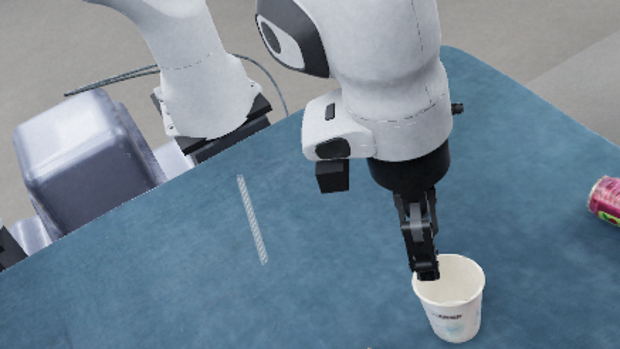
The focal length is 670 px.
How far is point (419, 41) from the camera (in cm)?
49.7
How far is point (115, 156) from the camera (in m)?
1.22
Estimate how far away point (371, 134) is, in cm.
55.7
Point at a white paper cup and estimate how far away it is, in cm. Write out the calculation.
Pixel: (457, 284)
Edges: (425, 311), (485, 281)
Apparent size = √((485 - 425)² + (311 - 281)²) = 67 px
Actual size ≈ 7.0 cm
Depth = focal length × actual size / apparent size = 670 × 7.0 / 67 = 70.0 cm
